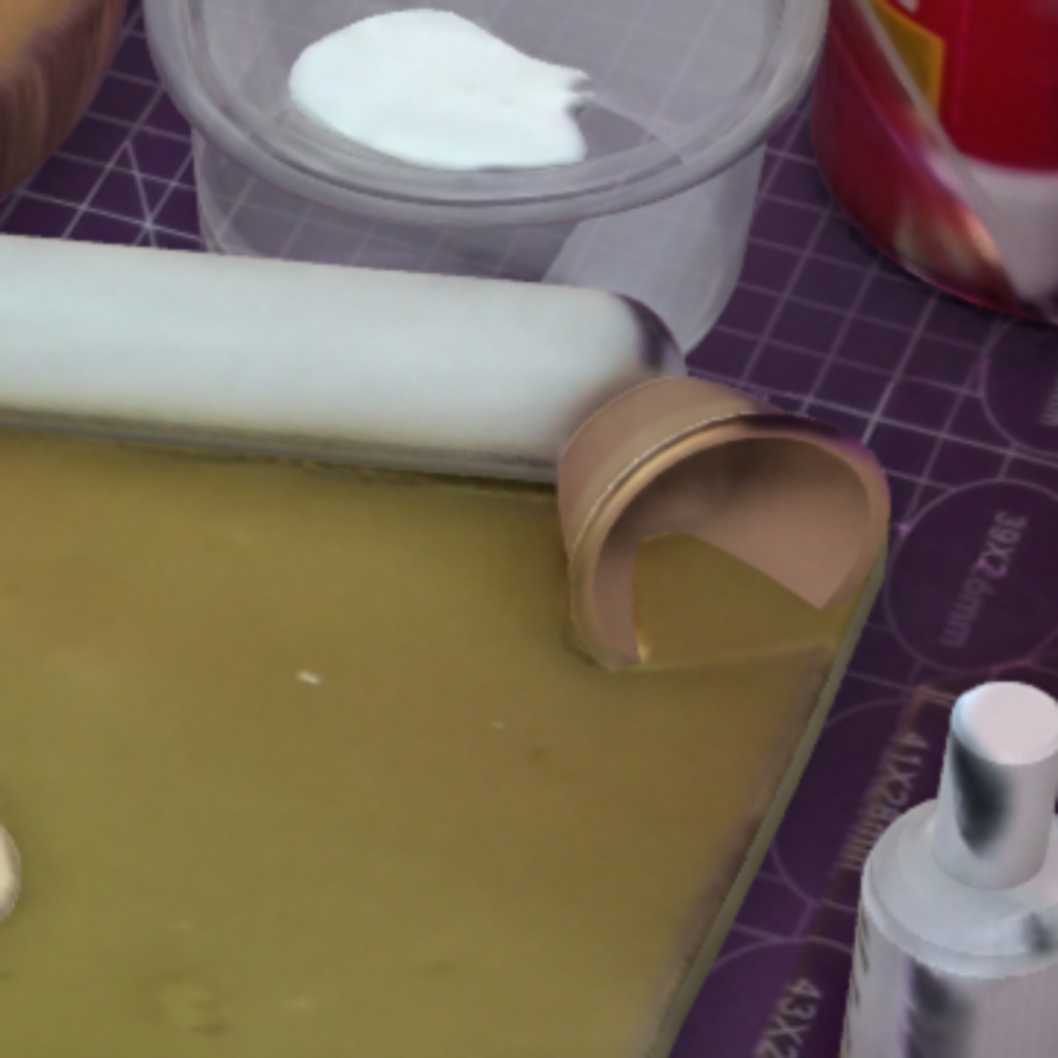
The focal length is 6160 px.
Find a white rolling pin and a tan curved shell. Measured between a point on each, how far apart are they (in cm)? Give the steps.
White rolling pin: pixel (480, 401), depth: about 82.6 cm
Tan curved shell: pixel (774, 462), depth: about 83.5 cm
Gap across the image: about 4.0 cm
Depth gap = 83.5 - 82.6 = 0.9 cm
Distance = sqrt(gap across the image^2 + depth gap^2) = sqrt(4.0^2 + 0.9^2) = 4.1 cm
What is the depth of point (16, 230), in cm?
89.4
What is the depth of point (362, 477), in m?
0.843
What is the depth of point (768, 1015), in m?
0.790
